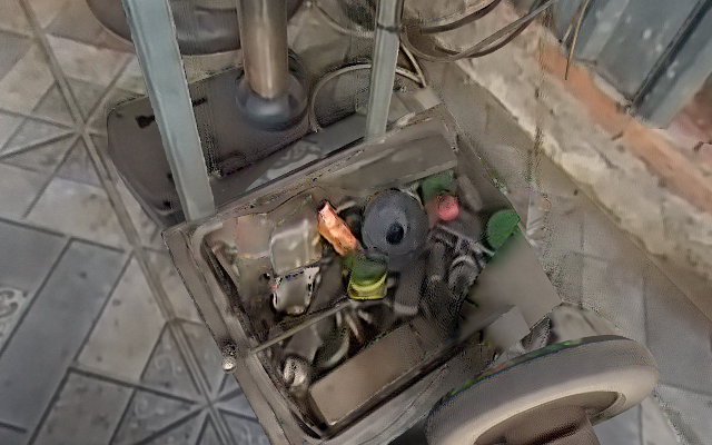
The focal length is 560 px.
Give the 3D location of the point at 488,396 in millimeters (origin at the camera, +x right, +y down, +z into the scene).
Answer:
(74, 97, 313)

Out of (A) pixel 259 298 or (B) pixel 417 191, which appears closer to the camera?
(A) pixel 259 298

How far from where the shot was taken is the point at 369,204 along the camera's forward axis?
0.605 meters

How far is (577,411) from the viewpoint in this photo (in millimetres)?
339

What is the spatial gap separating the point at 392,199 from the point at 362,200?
4.7 centimetres

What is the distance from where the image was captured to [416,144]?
2.211ft

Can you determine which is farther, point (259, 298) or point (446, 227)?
point (446, 227)

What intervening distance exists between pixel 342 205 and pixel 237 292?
15.8cm

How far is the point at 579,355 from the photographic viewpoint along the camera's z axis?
0.308 metres

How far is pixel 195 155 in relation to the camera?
53.2 cm

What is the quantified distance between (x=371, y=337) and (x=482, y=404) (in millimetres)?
250

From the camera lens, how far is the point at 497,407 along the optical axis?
310 millimetres

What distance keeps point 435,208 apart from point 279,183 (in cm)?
18.0

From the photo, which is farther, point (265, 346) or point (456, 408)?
point (265, 346)

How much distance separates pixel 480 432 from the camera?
0.330 meters

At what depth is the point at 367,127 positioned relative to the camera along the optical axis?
66.5cm

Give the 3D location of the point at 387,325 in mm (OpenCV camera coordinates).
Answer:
(32, 103, 562)

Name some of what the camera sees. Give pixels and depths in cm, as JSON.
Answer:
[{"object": "dark grey disc", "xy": [393, 217], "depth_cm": 59.7}, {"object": "brown block", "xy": [329, 391], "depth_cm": 49.9}, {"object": "cable", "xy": [425, 57], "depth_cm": 57.0}, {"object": "translucent plastic box", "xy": [300, 228], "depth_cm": 57.2}, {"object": "green yellow cylinder", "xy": [375, 282], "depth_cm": 54.8}]
